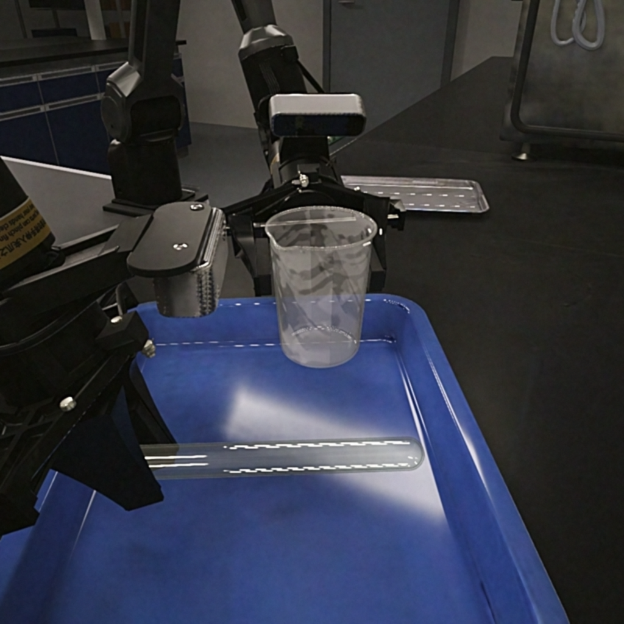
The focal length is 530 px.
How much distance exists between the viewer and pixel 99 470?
0.261 meters

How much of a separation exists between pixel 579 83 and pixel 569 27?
91 millimetres

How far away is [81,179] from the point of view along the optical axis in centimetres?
88.8

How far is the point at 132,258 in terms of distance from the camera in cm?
20.6

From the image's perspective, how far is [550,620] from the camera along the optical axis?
0.784ft

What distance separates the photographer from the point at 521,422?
400 millimetres

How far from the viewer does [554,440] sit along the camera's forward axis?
1.260 ft

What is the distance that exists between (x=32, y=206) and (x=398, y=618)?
0.863ft

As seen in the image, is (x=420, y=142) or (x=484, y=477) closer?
(x=484, y=477)

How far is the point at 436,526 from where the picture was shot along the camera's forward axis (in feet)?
1.047

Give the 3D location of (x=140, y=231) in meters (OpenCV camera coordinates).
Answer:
(-0.073, -0.034, 0.226)

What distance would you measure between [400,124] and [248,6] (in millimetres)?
865

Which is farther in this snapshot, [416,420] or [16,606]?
[416,420]

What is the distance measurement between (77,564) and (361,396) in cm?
22.4

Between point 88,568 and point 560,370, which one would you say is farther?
point 560,370

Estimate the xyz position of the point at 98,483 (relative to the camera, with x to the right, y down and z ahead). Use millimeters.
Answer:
(-107, 86, 267)

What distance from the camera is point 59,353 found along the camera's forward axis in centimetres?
22.5
